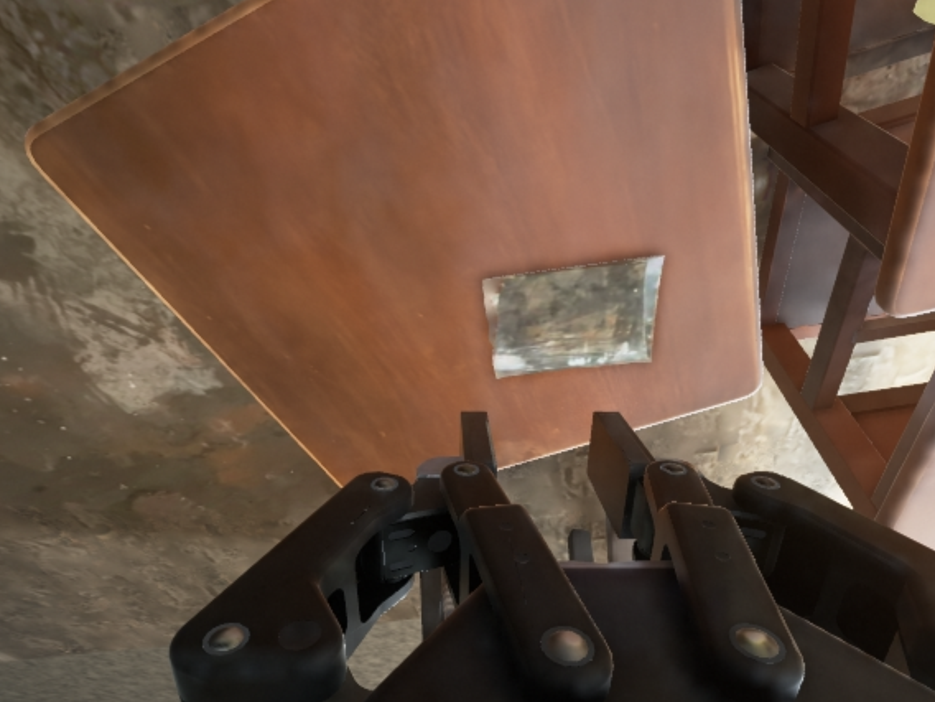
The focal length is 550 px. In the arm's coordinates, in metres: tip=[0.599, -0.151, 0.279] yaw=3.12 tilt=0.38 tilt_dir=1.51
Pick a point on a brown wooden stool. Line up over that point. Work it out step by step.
Brown wooden stool: pixel (219, 154)
Going straight down, the gripper lands at: (497, 161)
Error right in the picture ≈ -0.168 m
Error up in the picture ≈ 0.001 m
Picture right, in the arm's axes = (cos(yaw), sin(yaw)) = (cos(3.12), sin(3.12)) = (-1.000, 0.022)
Picture up, in the arm's axes = (-sin(yaw), cos(yaw)) = (-0.022, -1.000)
Move = error right × picture right + error up × picture up = -0.168 × (-1.000, 0.022) + 0.001 × (-0.022, -1.000) = (0.168, -0.005) m
New position = tip + move = (0.599, -0.151) + (0.168, -0.005) = (0.767, -0.156) m
Distance to move = √(0.168² + (-0.005)²) = 0.168 m
Lined up to begin with (within 0.02 m)? 0.168 ≥ 0.02, so no
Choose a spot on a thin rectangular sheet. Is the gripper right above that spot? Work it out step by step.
Thin rectangular sheet: pixel (530, 327)
Going straight down, the gripper lands at: (497, 161)
Error right in the picture ≈ 0.035 m
Error up in the picture ≈ -0.122 m
Picture right, in the arm's axes = (cos(yaw), sin(yaw)) = (cos(3.12), sin(3.12)) = (-1.000, 0.022)
Picture up, in the arm's axes = (-sin(yaw), cos(yaw)) = (-0.022, -1.000)
Move = error right × picture right + error up × picture up = 0.035 × (-1.000, 0.022) + (-0.122) × (-0.022, -1.000) = (-0.032, 0.123) m
New position = tip + move = (0.599, -0.151) + (-0.032, 0.123) = (0.567, -0.028) m
Distance to move = √((-0.032)² + 0.123²) = 0.127 m
Lined up (within 0.02 m)? 0.127 ≥ 0.02, so no
